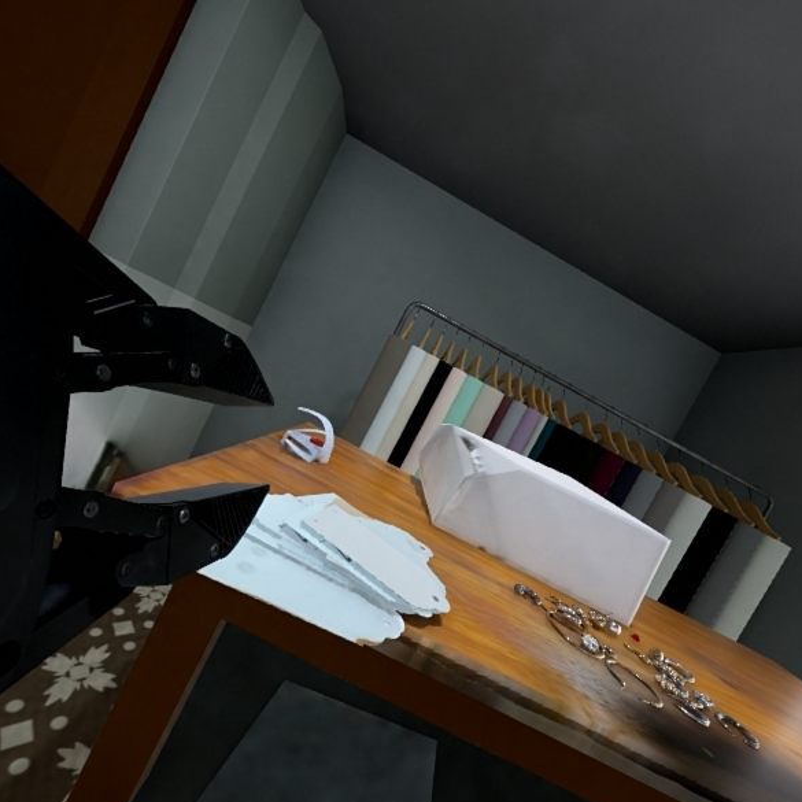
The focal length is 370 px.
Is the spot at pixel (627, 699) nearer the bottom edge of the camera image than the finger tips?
Yes.
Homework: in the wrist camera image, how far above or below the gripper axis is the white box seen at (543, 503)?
Offset is 2.9 inches down.
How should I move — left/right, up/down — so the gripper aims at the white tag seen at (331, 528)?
The move is 0.8 inches to the right and 2.5 inches down.
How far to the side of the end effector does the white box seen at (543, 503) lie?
From here, 9.8 inches to the right.
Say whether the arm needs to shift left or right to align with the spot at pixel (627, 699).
Pretty sure it's right.
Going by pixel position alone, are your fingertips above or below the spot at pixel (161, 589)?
In the photo, the fingertips are above the spot at pixel (161, 589).
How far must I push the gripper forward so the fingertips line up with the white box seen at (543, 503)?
Looks like 12.9 inches.
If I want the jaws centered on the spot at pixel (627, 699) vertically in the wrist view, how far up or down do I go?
Should be 8.0 inches down.
